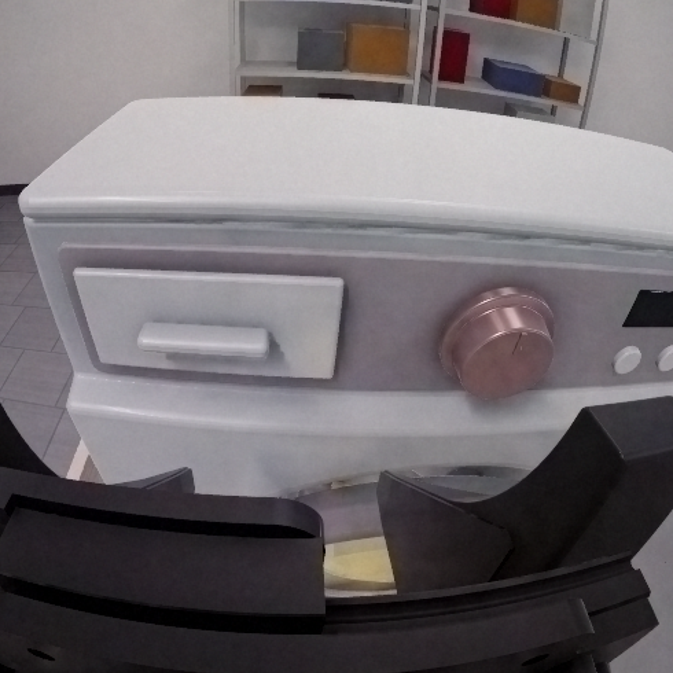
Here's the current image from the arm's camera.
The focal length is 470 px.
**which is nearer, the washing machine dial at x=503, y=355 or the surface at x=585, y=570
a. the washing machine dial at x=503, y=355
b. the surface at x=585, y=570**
b

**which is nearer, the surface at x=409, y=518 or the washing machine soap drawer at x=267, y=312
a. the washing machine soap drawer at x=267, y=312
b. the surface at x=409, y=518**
b

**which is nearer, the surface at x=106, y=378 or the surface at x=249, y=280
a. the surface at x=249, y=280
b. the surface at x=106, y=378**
a

